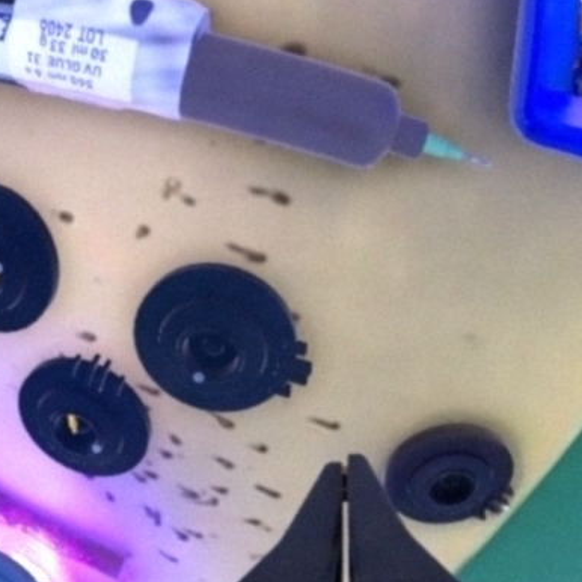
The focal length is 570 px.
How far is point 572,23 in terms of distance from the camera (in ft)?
0.44

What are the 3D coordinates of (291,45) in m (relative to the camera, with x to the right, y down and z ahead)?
(-0.001, -0.067, 0.147)

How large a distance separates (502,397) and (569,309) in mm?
40

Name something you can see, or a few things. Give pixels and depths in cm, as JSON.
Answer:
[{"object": "black disc", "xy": [226, 333], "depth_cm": 17.5}, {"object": "syringe", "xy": [59, 44], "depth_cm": 12.7}]

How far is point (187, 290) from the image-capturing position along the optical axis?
0.574ft

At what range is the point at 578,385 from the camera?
189 mm

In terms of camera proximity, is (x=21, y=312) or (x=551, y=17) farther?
(x=21, y=312)

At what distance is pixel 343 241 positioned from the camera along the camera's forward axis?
6.75 inches

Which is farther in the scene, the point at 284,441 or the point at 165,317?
the point at 284,441

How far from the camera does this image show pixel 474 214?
0.539ft

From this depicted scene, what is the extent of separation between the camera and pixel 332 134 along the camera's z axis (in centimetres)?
13.5

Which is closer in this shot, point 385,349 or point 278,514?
point 385,349

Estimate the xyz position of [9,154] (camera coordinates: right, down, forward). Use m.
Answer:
(-0.090, -0.043, 0.166)

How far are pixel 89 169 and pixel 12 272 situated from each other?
0.04 m

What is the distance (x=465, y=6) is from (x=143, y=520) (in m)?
0.23

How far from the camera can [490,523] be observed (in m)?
0.22

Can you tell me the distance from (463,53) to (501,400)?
0.392 feet

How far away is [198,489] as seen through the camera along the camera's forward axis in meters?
0.22
